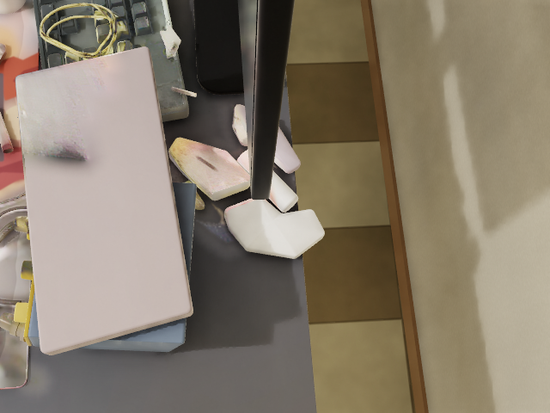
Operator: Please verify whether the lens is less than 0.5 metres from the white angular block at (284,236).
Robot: No
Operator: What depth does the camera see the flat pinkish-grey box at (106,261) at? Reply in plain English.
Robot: The depth of the flat pinkish-grey box at (106,261) is 0.56 metres.
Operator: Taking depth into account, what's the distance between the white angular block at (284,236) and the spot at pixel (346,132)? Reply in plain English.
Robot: The Euclidean distance from the white angular block at (284,236) to the spot at pixel (346,132) measures 0.92 metres.
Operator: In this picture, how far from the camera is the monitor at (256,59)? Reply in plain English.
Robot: The monitor at (256,59) has a depth from the camera of 0.36 metres.
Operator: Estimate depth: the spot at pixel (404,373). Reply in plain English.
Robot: Looking through the camera, the spot at pixel (404,373) is about 1.39 metres away.
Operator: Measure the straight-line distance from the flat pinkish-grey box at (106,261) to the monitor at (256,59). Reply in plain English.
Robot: The distance separating the flat pinkish-grey box at (106,261) and the monitor at (256,59) is roughly 0.28 metres.
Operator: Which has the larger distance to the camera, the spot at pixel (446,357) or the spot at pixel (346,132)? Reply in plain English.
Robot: Of the spot at pixel (446,357) and the spot at pixel (346,132), the one farther from the camera is the spot at pixel (346,132).
